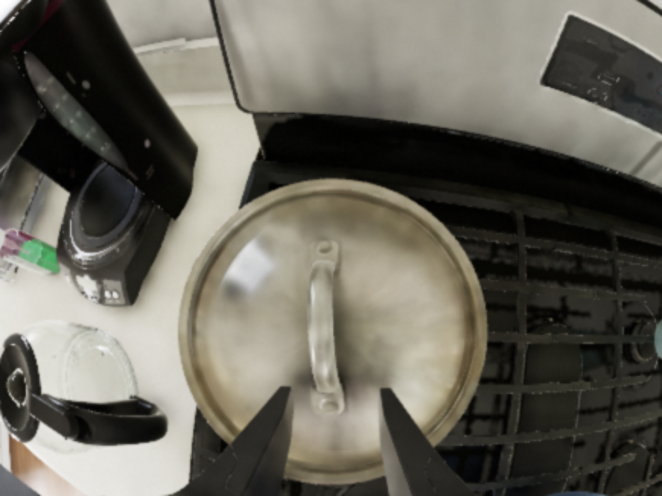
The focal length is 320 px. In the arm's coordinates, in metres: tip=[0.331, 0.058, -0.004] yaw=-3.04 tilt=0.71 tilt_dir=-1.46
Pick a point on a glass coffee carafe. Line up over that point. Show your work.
Glass coffee carafe: at (72, 355)
Where the gripper would land: (341, 381)
Offset right in the image ≈ -0.255 m
Offset up in the image ≈ -0.014 m, ignoring height (the point only appears above the landing spot because of the viewpoint)
Image right, in the arm's axes = (cos(yaw), sin(yaw)) = (cos(-3.04), sin(-3.04)) = (-0.995, -0.101)
Image up, in the arm's axes = (-sin(yaw), cos(yaw)) = (0.101, -0.995)
Move = offset right * image right + offset up * image up = -0.255 * (-0.995, -0.101) + (-0.014) * (0.101, -0.995) = (0.252, 0.040) m
Goal = tip + move = (0.331, 0.058) + (0.252, 0.040) = (0.583, 0.098) m
Length of the move = sqrt(0.252^2 + 0.040^2) = 0.255 m
Lined up to begin with (within 0.02 m)? 0.255 >= 0.02, so no
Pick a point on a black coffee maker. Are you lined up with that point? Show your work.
Black coffee maker: at (25, 96)
Where the gripper would land: (341, 381)
Offset right in the image ≈ -0.237 m
Offset up in the image ≈ 0.164 m
Image right, in the arm's axes = (cos(yaw), sin(yaw)) = (cos(-3.04), sin(-3.04)) = (-0.995, -0.101)
Image up, in the arm's axes = (-sin(yaw), cos(yaw)) = (0.101, -0.995)
Move = offset right * image right + offset up * image up = -0.237 * (-0.995, -0.101) + 0.164 * (0.101, -0.995) = (0.252, -0.139) m
Goal = tip + move = (0.331, 0.058) + (0.252, -0.139) = (0.583, -0.081) m
Length of the move = sqrt(0.252^2 + (-0.139)^2) = 0.288 m
Lined up (within 0.02 m)? 0.288 >= 0.02, so no
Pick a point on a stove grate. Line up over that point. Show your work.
Stove grate: at (410, 189)
Where the gripper would land: (341, 381)
Offset right in the image ≈ 0.066 m
Offset up in the image ≈ 0.177 m
Image right, in the arm's axes = (cos(yaw), sin(yaw)) = (cos(-3.04), sin(-3.04)) = (-0.995, -0.101)
Image up, in the arm's axes = (-sin(yaw), cos(yaw)) = (0.101, -0.995)
Move = offset right * image right + offset up * image up = 0.066 * (-0.995, -0.101) + 0.177 * (0.101, -0.995) = (-0.048, -0.183) m
Goal = tip + move = (0.331, 0.058) + (-0.048, -0.183) = (0.283, -0.125) m
Length of the move = sqrt((-0.048)^2 + (-0.183)^2) = 0.189 m
Lined up to begin with (within 0.02 m)? 0.189 >= 0.02, so no
